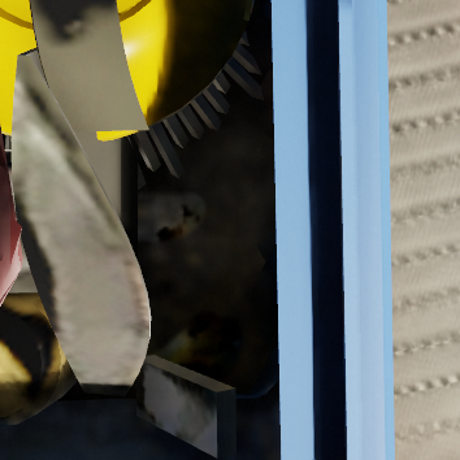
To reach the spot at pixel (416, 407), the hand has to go right.
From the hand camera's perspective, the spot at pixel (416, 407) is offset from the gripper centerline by 5 inches down.
